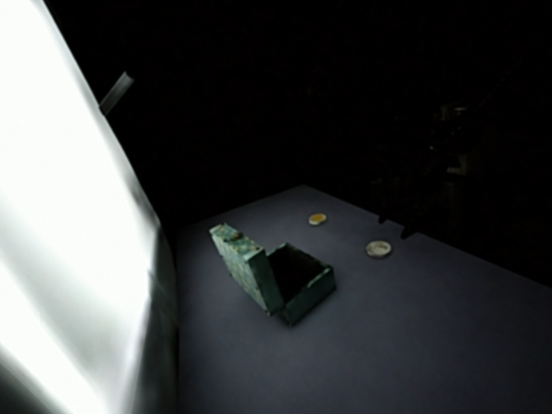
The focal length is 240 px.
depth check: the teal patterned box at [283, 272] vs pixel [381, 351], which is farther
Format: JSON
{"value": "teal patterned box at [283, 272]"}
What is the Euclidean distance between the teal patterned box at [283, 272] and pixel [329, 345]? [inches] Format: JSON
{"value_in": 8.3}
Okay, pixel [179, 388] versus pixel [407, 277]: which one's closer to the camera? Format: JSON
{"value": "pixel [179, 388]"}
